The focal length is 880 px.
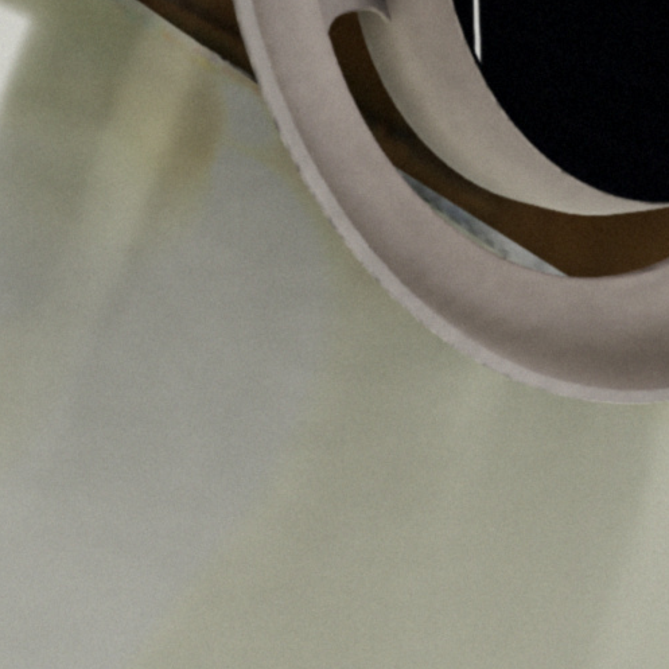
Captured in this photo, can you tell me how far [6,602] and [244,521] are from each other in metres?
0.052

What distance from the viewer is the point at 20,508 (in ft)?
0.587

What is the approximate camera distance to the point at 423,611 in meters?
0.226

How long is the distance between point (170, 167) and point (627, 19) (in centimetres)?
9.7

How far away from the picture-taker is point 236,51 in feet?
0.648

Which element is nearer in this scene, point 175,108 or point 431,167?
point 175,108

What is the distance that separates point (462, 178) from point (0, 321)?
119 millimetres

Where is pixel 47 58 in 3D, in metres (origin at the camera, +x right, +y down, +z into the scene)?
(-0.056, -0.054, 0.171)

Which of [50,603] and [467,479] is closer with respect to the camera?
[50,603]

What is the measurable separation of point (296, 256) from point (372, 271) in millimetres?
85

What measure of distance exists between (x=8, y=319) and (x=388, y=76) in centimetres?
8.8

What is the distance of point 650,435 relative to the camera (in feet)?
0.839

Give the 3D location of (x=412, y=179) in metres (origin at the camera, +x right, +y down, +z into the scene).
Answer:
(0.020, -0.039, 0.218)

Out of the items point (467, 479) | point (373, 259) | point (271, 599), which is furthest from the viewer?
point (467, 479)

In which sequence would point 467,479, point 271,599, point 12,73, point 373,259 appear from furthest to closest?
point 467,479 → point 271,599 → point 12,73 → point 373,259

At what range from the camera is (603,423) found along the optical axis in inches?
9.72

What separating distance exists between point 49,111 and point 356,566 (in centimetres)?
12.5

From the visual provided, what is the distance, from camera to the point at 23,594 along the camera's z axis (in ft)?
0.595

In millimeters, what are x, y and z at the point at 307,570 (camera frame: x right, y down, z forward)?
(-6, 56, 210)

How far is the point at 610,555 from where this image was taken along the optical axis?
10.00 inches

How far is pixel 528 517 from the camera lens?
0.782 feet

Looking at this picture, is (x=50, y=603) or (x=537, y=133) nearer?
(x=537, y=133)

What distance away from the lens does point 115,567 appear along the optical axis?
18.9 centimetres
